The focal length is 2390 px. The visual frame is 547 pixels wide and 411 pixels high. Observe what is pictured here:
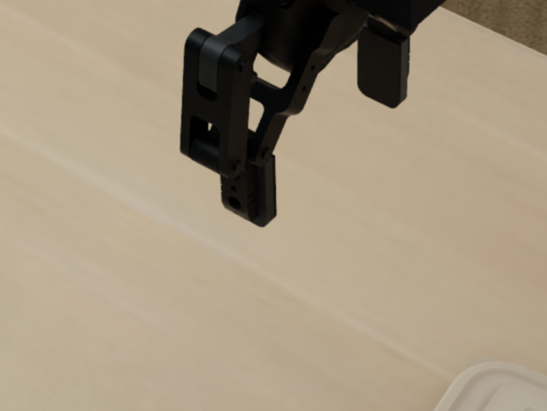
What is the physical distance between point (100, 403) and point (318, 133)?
252 mm

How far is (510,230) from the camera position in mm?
1416

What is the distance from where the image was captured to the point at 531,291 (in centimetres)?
138.1

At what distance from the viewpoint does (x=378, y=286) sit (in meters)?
1.383

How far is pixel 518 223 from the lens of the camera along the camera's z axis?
142.0cm

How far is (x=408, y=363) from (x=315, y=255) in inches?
3.89

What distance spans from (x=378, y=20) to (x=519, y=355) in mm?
381

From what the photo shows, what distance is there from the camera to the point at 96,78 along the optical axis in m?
1.512

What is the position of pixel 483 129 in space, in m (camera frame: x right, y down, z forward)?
(0.130, -0.047, 1.479)

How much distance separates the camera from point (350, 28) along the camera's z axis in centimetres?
96.9

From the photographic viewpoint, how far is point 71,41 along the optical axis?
1.537 m

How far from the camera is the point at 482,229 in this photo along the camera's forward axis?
141.7cm

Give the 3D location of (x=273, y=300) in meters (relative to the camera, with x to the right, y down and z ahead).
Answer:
(0.000, 0.054, 1.375)

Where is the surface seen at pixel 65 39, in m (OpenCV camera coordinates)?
(-0.134, -0.107, 1.539)

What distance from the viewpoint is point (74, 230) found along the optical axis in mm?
1415

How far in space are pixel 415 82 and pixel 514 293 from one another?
7.47 inches

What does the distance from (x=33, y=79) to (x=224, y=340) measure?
255 millimetres
